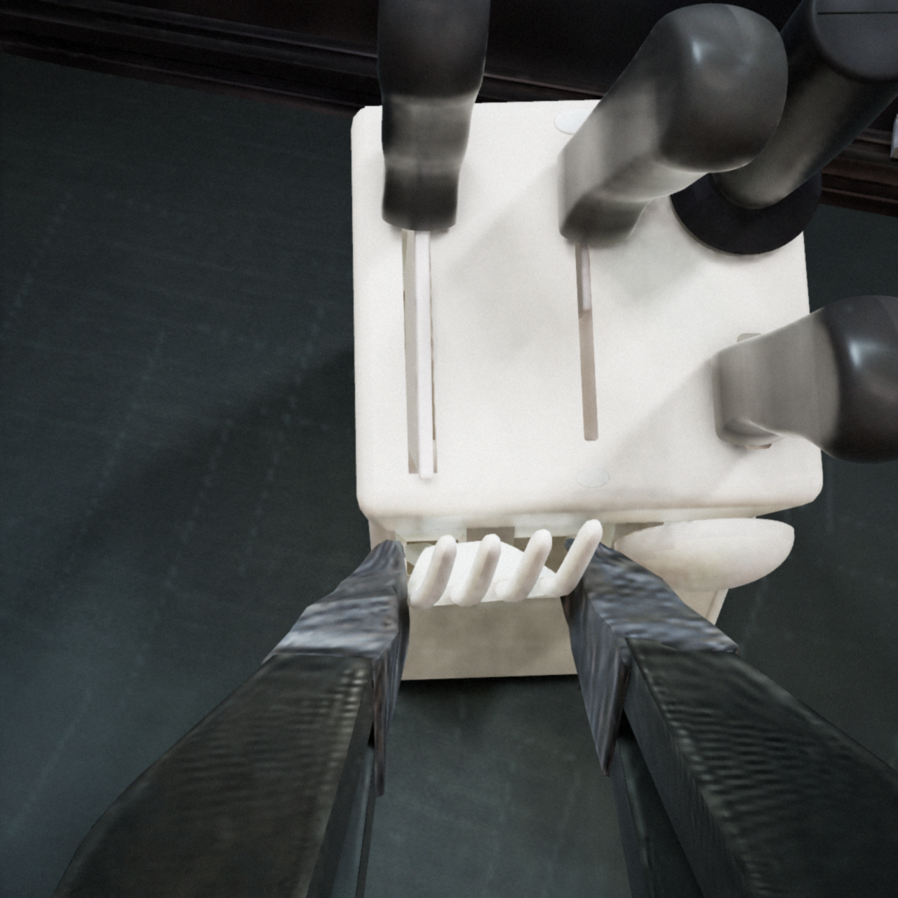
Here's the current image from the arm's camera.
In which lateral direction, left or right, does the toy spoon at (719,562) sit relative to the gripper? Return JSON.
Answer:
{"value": "right"}
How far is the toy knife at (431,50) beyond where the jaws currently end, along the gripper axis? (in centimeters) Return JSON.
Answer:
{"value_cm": 0.5}
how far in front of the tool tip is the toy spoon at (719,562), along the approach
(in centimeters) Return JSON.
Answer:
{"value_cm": 0.6}
